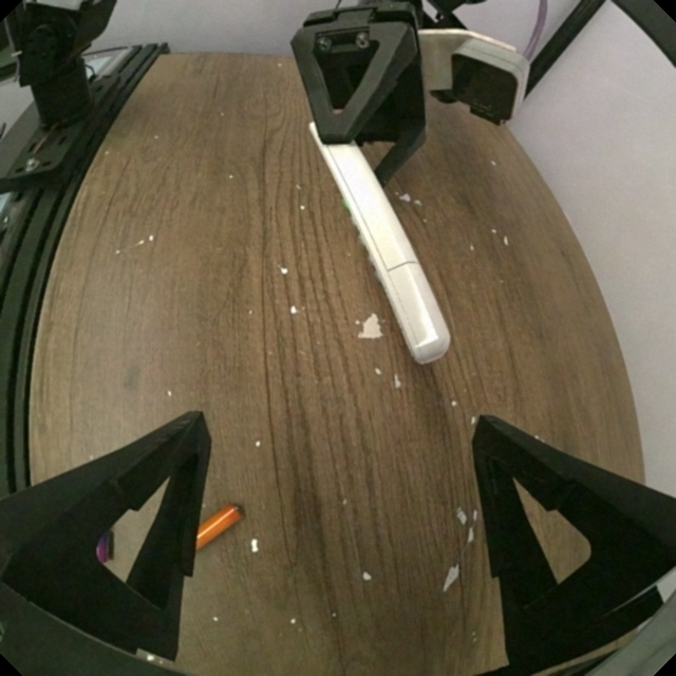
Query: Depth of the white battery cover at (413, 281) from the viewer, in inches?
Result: About 4.5 inches.
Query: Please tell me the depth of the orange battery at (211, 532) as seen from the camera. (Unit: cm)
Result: About 14.9 centimeters.
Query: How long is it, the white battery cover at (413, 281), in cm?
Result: About 3.7 centimeters.
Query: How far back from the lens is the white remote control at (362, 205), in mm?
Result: About 122 millimeters.
